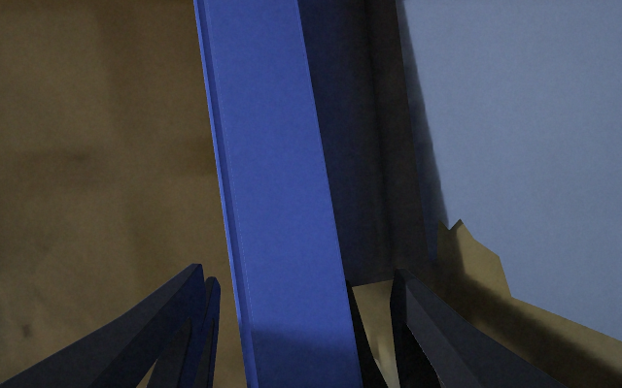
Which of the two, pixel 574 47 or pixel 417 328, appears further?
pixel 417 328

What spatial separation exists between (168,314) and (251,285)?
1.9 cm

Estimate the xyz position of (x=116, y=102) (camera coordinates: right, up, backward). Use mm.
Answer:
(-206, 97, -432)

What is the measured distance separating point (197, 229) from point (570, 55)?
1.356ft

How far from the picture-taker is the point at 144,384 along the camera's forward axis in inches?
17.21

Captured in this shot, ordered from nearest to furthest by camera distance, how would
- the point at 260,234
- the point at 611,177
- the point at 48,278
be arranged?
the point at 611,177 → the point at 260,234 → the point at 48,278

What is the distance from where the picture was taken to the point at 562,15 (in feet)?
0.228

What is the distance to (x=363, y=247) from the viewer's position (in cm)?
17.7

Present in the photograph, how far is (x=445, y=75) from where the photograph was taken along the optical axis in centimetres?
10.9

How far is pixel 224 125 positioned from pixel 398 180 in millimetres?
88

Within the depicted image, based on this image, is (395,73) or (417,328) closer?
(417,328)

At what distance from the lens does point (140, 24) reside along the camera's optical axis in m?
0.436

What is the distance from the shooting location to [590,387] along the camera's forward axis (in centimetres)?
7.9

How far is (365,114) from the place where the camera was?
0.172 meters

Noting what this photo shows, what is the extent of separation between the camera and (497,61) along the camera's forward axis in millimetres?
88

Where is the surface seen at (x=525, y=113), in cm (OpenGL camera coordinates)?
(4.3, 1.6, -8.2)

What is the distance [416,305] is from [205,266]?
1.247 feet
